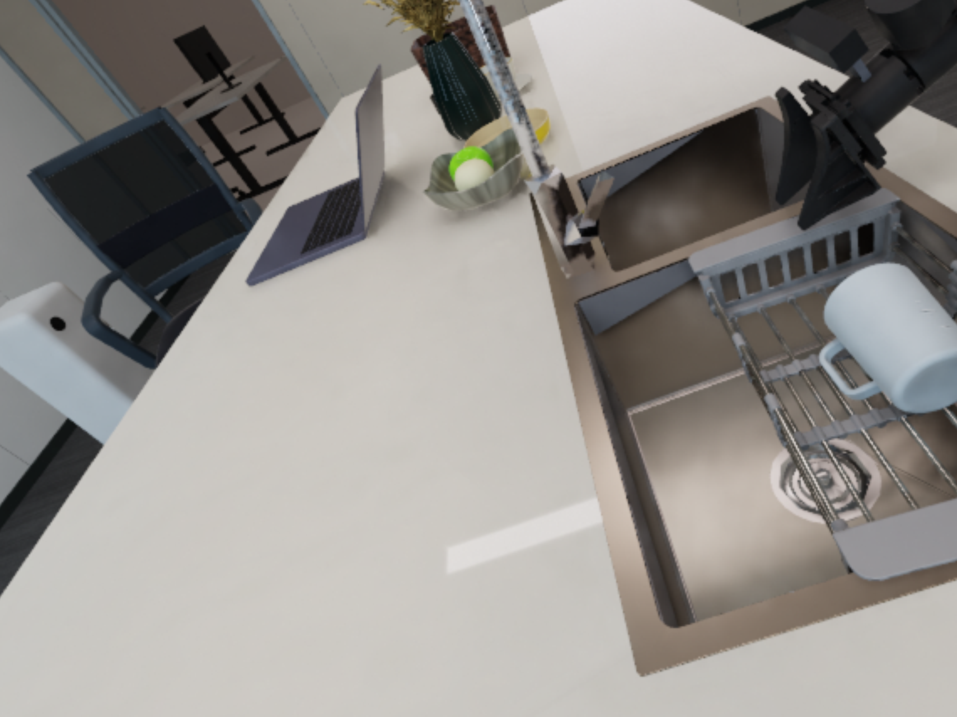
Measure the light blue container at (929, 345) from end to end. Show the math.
Actual size ~ 13.3 cm
Edges: (838, 285), (941, 407)
Size in pixels = sqrt((941 - 838)**2 + (407 - 285)**2) = 160 px
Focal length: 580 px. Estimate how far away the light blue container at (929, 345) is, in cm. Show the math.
Distance from the camera = focal length * actual size / size in pixels = 580 * 13.3 / 160 = 48.2 cm
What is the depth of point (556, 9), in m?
2.087
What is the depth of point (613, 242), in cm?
100.7
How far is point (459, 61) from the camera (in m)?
1.189
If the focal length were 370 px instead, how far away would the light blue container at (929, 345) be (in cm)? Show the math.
Distance from the camera = focal length * actual size / size in pixels = 370 * 13.3 / 160 = 30.8 cm
